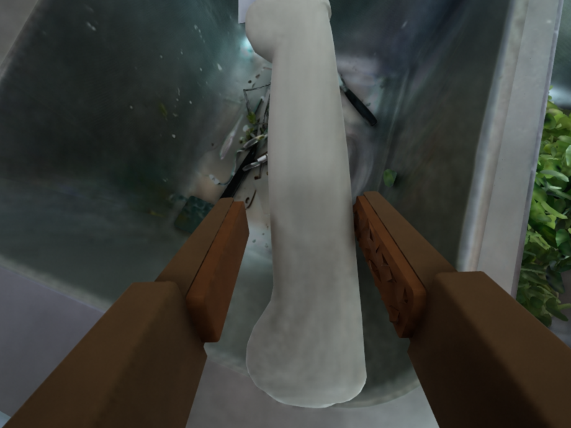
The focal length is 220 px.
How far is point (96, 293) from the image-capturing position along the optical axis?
0.163 meters

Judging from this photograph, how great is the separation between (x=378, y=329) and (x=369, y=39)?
0.500 meters

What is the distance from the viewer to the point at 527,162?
0.435ft

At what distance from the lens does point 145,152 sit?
0.358 metres

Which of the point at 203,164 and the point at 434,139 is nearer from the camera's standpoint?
the point at 434,139

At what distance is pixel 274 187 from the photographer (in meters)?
0.064

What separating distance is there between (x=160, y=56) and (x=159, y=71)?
0.071ft

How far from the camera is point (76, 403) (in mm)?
22

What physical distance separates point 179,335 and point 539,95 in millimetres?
229

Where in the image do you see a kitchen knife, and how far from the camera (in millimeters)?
(324, 330), 53 millimeters

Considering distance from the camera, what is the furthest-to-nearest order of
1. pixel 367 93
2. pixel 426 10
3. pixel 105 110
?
pixel 367 93, pixel 426 10, pixel 105 110

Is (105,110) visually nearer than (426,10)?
Yes

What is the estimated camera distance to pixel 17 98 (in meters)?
0.210

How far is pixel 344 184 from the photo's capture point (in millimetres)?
62

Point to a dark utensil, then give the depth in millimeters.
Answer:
(229,191), 453 millimeters

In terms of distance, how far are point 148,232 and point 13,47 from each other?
0.251m

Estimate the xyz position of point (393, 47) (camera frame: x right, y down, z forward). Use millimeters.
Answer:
(209, -324, 410)

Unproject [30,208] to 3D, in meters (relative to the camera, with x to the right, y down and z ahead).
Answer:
(-0.260, -0.007, 0.232)

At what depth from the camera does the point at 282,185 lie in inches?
2.44
